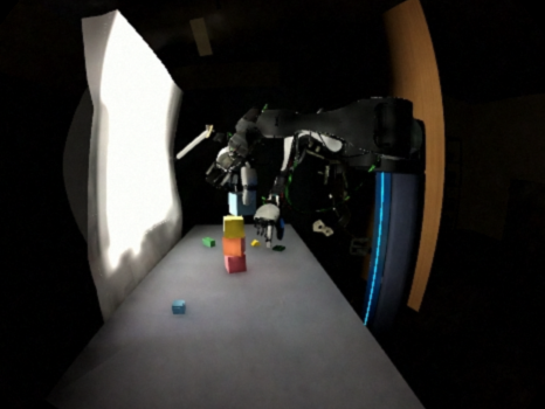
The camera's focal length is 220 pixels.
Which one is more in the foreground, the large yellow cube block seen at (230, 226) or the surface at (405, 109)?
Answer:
The surface at (405, 109) is closest.
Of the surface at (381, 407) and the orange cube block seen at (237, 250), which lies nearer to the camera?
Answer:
The surface at (381, 407), I think.
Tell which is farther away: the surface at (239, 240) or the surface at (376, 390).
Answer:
The farther one is the surface at (239, 240).
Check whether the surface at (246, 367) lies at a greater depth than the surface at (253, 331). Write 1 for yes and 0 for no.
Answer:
0
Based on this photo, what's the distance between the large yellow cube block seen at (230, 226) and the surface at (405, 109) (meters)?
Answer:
Around 0.552 meters, point to point.
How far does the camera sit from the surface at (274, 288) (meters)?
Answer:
0.609 meters, roughly.
